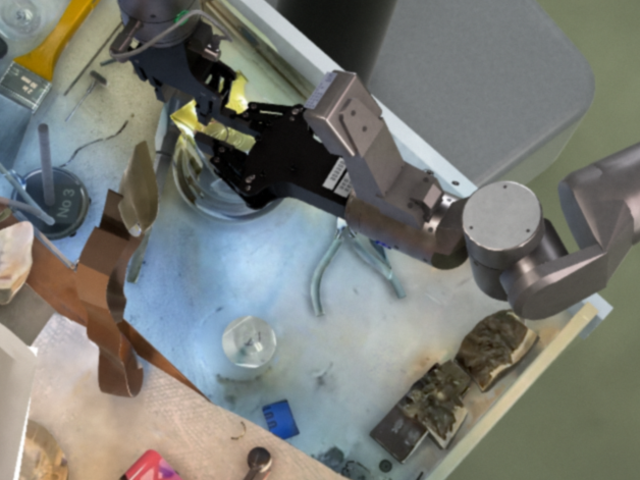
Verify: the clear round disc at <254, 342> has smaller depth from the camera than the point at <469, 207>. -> nope
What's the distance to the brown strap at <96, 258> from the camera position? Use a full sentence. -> The photo places the brown strap at <96, 258> at a depth of 3.4 ft.
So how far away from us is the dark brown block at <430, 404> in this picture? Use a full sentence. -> Along the camera's viewing axis, the dark brown block at <430, 404> is 5.4 ft out.
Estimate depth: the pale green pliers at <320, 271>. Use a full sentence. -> The pale green pliers at <320, 271> are at a depth of 5.5 ft.
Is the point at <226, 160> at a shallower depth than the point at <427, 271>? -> yep
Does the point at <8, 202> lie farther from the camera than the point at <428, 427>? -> nope
